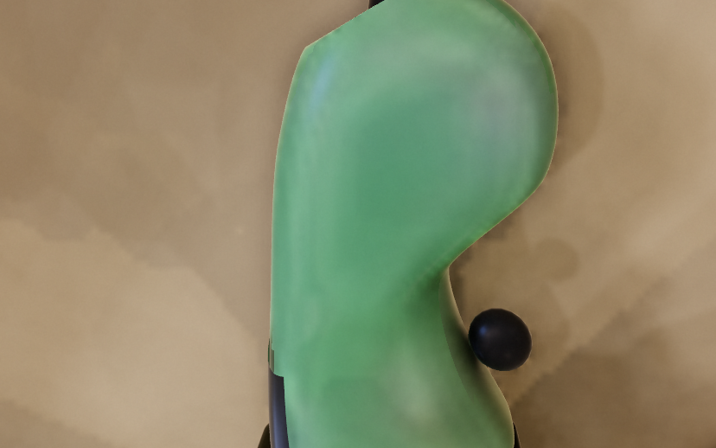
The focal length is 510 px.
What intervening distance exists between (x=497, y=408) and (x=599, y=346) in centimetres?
5.2

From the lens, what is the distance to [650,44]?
8.5 centimetres

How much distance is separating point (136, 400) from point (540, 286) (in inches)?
4.30

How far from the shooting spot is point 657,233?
0.341ft

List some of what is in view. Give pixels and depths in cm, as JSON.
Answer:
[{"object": "green lighter", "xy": [444, 138], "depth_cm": 6.2}]

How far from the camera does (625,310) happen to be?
0.12m

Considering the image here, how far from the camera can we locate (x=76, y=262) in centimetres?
12.4

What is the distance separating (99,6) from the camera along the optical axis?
9.4cm

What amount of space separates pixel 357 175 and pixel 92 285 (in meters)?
0.09

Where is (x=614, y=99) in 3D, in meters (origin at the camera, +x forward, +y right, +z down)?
(0.091, 0.049, -0.024)

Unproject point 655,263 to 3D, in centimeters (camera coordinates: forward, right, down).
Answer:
(10.8, 6.7, 0.9)

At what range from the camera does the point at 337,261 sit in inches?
2.81

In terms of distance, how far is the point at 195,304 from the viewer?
127 mm

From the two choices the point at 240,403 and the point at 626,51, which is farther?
the point at 240,403

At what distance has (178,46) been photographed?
9.6 cm

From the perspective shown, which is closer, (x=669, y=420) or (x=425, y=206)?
(x=425, y=206)

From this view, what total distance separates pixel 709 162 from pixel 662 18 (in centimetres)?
3.2

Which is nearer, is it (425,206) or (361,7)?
(425,206)
